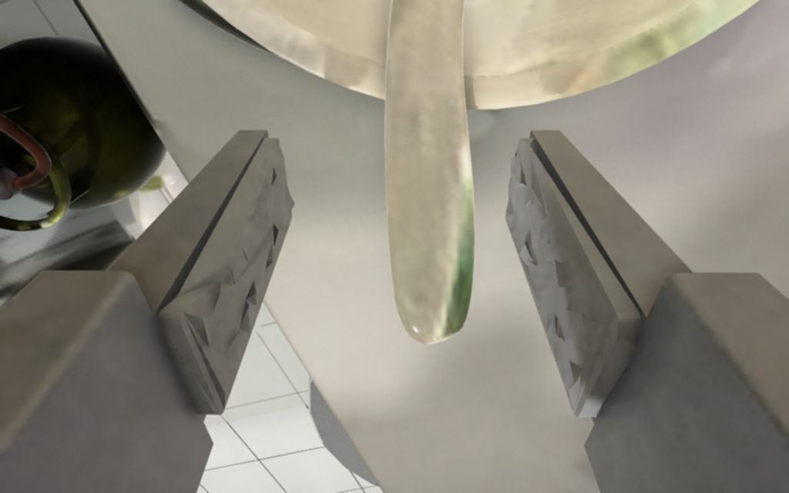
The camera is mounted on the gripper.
* **the surface at [394, 223] separation from fingertips:** 21 mm.
* **the surface at [276, 26] left/right of gripper:** Left.
* **L/R offset from the fingertips to the surface at [421, 243]:** Right: 5 mm.
